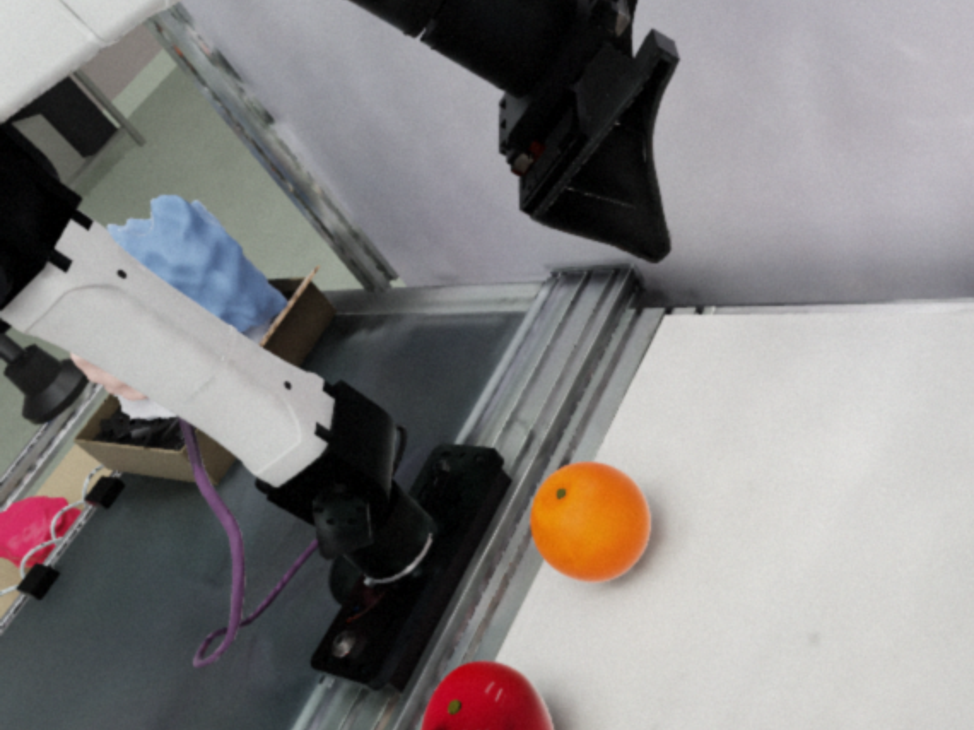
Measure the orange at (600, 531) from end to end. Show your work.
True span ≈ 7.8 cm
Opposite edges: (547, 478), (633, 564)
Span in the image = sqrt((633 - 547)^2 + (564 - 478)^2) = 122 px
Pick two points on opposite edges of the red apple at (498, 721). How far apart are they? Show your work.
True span ≈ 7.4 cm
Opposite edges: (422, 721), (551, 721)
Span in the image = 551 - 422 = 129 px
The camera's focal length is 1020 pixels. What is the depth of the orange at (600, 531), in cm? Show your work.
Distance from the camera = focal length * true span / span in the image = 1020 * 7.8 / 122 = 65.2 cm
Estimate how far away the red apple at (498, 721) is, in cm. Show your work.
Distance from the camera = focal length * true span / span in the image = 1020 * 7.4 / 129 = 58.5 cm
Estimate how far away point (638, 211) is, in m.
0.502
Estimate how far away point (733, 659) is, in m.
0.598
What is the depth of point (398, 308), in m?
1.046
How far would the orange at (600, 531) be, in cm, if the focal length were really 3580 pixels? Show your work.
Distance from the camera = focal length * true span / span in the image = 3580 * 7.8 / 122 = 228.9 cm
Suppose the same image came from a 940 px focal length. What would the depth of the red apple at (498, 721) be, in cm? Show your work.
Distance from the camera = focal length * true span / span in the image = 940 * 7.4 / 129 = 53.9 cm
